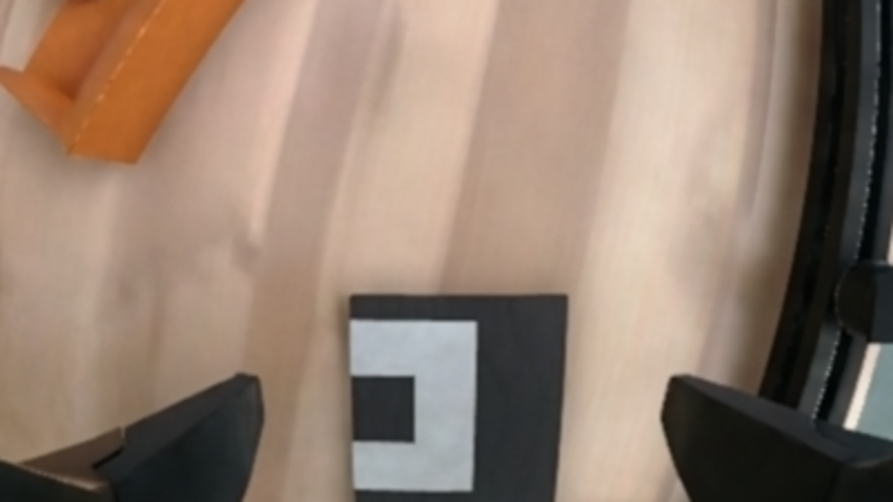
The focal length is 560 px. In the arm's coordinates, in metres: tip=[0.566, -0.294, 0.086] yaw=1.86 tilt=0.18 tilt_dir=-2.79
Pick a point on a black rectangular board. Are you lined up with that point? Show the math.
Black rectangular board: at (432, 449)
Spot straight below the gripper: (464, 372)
Gap right in the image ≈ -0.008 m
Gap up in the image ≈ -0.020 m
Image right, in the arm's axes = (cos(yaw), sin(yaw)) = (cos(1.86), sin(1.86)) = (-0.285, 0.958)
Image up, in the arm's axes = (-sin(yaw), cos(yaw)) = (-0.958, -0.285)
Move = gap right · image right + gap up · image up = -0.008 · (-0.285, 0.958) + (-0.020) · (-0.958, -0.285) = (0.021, -0.002) m
New position = tip + move = (0.566, -0.294) + (0.021, -0.002) = (0.587, -0.296) m
Distance to move = √(0.021² + (-0.002)²) = 0.021 m
Lined up (within 0.02 m)? 0.021 ≥ 0.02, so no
